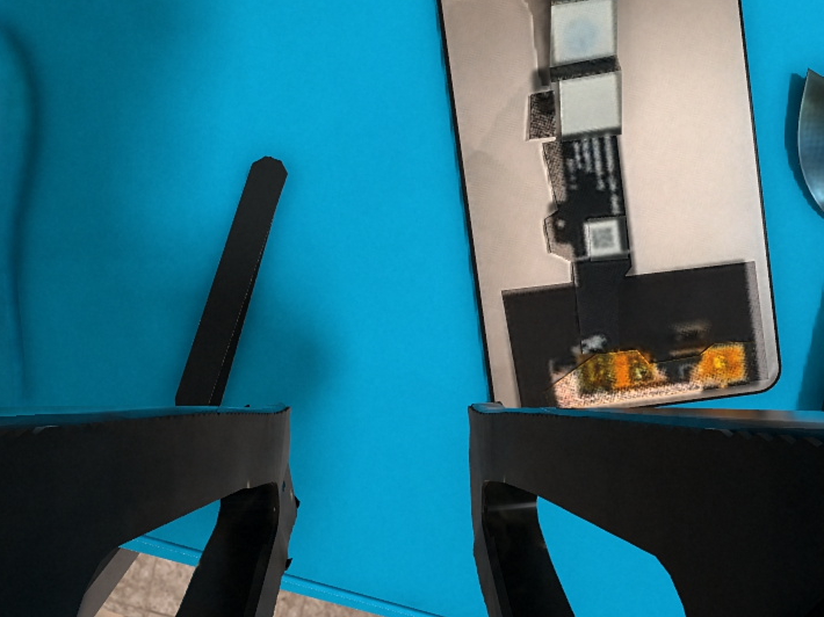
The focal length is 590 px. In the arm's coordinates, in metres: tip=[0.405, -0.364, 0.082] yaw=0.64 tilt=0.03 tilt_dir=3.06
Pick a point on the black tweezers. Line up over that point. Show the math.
Black tweezers: at (230, 313)
Going straight down, the gripper lands at: (385, 343)
Error right in the image ≈ -0.040 m
Error up in the image ≈ 0.008 m
Image right, in the arm's axes = (cos(yaw), sin(yaw)) = (cos(0.64), sin(0.64)) = (0.802, 0.597)
Image up, in the arm's axes = (-sin(yaw), cos(yaw)) = (-0.597, 0.802)
Move = error right * image right + error up * image up = -0.040 * (0.802, 0.597) + 0.008 * (-0.597, 0.802) = (-0.037, -0.017) m
New position = tip + move = (0.405, -0.364) + (-0.037, -0.017) = (0.368, -0.381) m
Length of the move = sqrt((-0.037)^2 + (-0.017)^2) = 0.041 m
Already lined up (within 0.02 m)? 0.041 >= 0.02, so no
